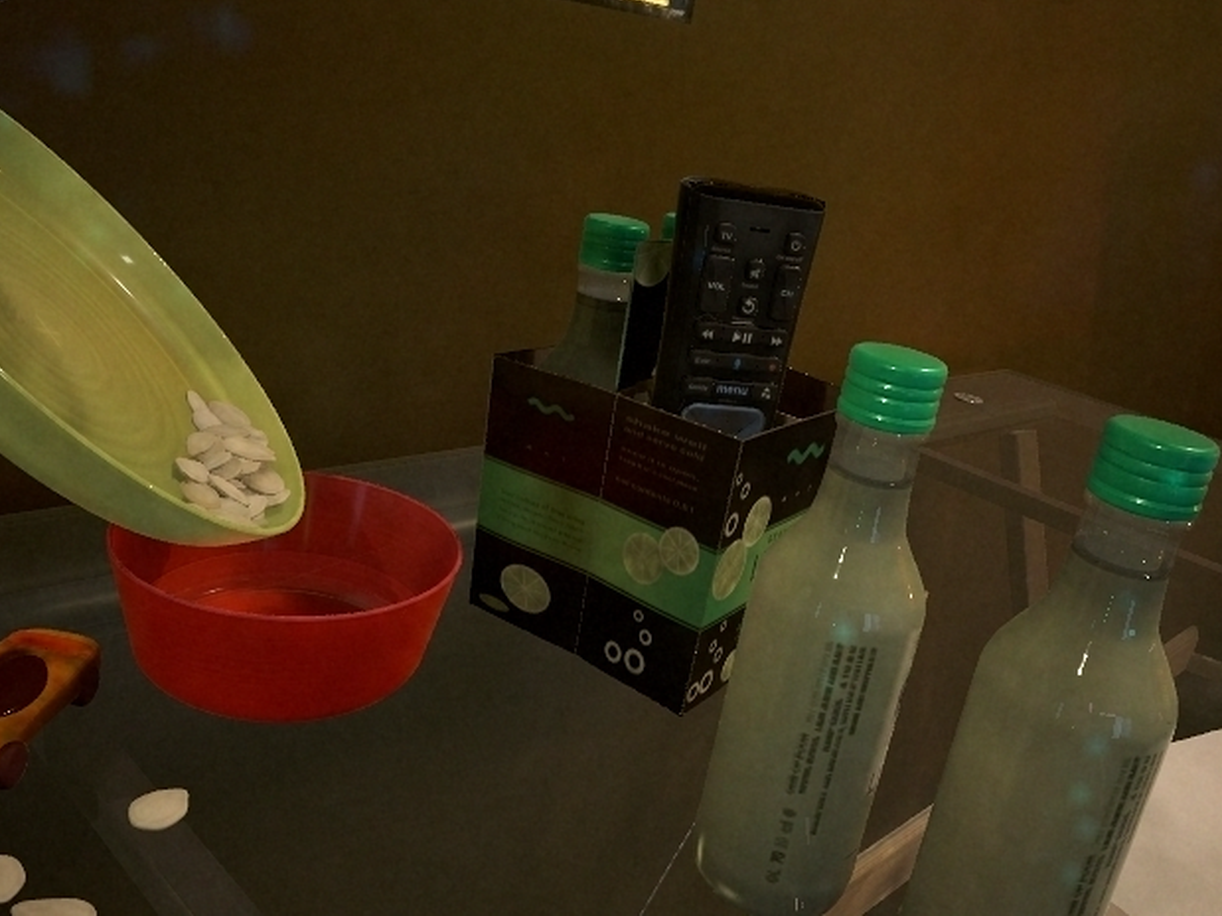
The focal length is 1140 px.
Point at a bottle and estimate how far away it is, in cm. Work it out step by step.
Pixel: (782, 820)
Opposite edges: (736, 648), (904, 690)
Span in the image = sqrt((904 - 736)^2 + (690 - 648)^2) = 173 px
Physical span: about 4.7 cm
Distance from the camera = focal length * physical span / span in the image = 1140 * 4.7 / 173 = 31.0 cm
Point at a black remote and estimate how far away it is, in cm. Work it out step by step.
Pixel: (747, 279)
Opposite edges: (667, 292), (797, 321)
Span in the image = sqrt((797 - 667)^2 + (321 - 292)^2) = 133 px
Physical span: about 4.9 cm
Distance from the camera = focal length * physical span / span in the image = 1140 * 4.9 / 133 = 42.0 cm
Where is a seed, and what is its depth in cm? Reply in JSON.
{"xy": [8, 871], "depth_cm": 29.5}
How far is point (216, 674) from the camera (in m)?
0.359
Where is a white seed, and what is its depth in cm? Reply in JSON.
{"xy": [152, 816], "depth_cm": 32.2}
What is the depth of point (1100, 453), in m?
0.269
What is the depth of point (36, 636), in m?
0.372
